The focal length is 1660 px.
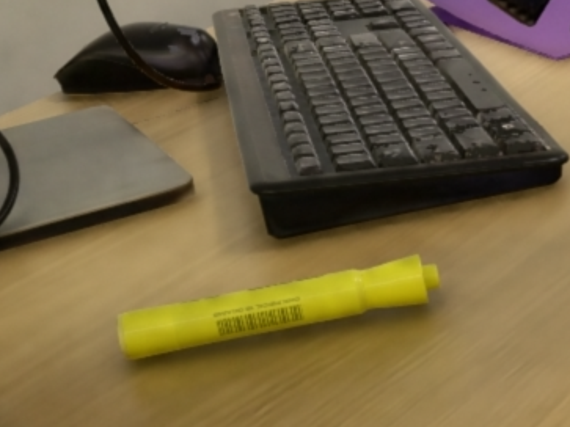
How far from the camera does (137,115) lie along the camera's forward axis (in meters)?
1.011

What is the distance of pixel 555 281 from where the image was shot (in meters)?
0.619

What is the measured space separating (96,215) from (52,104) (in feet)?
0.984

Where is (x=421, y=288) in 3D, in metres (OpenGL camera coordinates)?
(0.050, -0.028, -0.610)

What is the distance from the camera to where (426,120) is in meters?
0.788

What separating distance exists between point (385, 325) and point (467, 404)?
3.29 inches

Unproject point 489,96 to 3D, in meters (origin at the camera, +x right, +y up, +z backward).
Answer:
(0.101, 0.058, -0.819)

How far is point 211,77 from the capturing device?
3.426ft

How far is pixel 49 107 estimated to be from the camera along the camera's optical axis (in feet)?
3.537

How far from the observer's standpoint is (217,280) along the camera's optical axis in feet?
2.280

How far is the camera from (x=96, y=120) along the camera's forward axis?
3.206 ft

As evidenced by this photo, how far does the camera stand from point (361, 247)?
0.700 meters

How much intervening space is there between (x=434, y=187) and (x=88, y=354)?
0.575 feet

